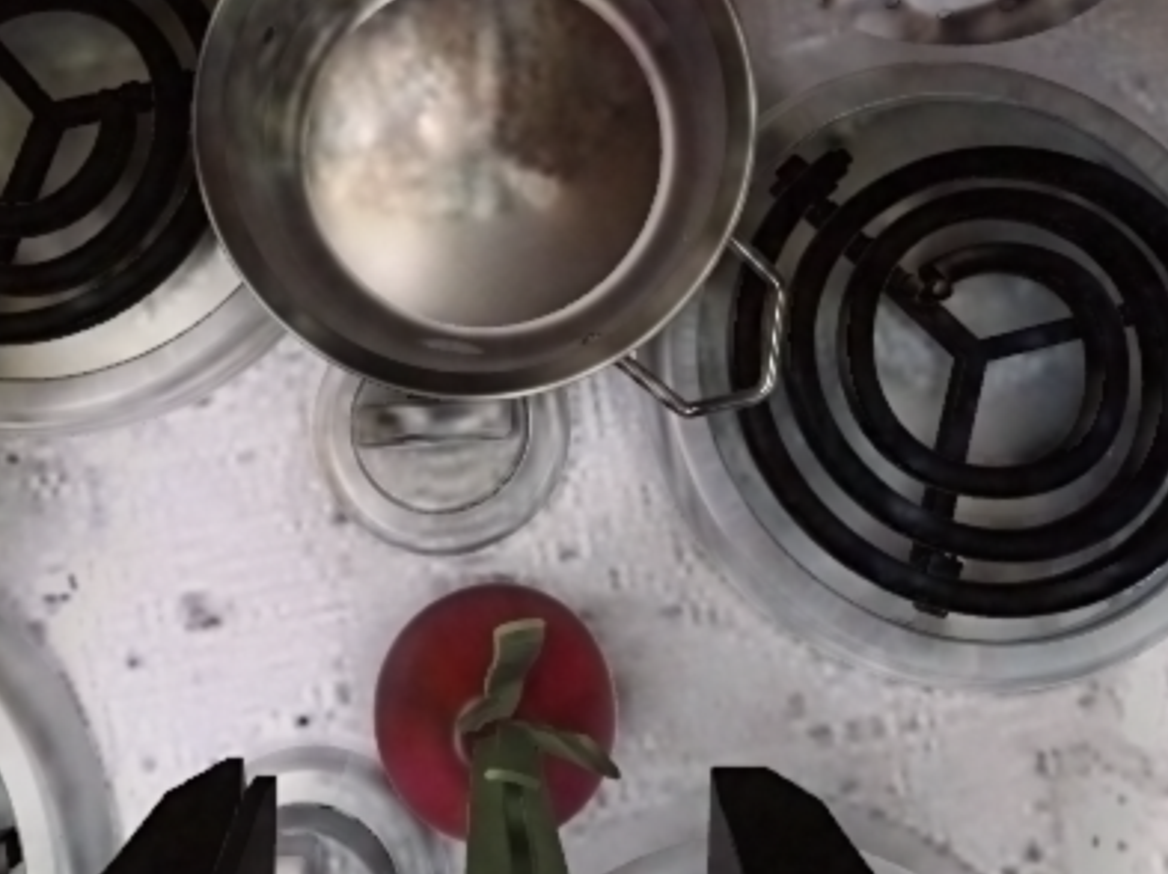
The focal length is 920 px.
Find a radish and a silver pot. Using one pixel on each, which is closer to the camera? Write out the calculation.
Radish: pixel (506, 697), depth ≈ 15.3 cm
Silver pot: pixel (586, 69), depth ≈ 19.1 cm
Comparison: 15.3 < 19.1
Answer: radish
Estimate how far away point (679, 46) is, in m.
0.183
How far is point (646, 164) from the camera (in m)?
0.190
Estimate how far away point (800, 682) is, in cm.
18.8
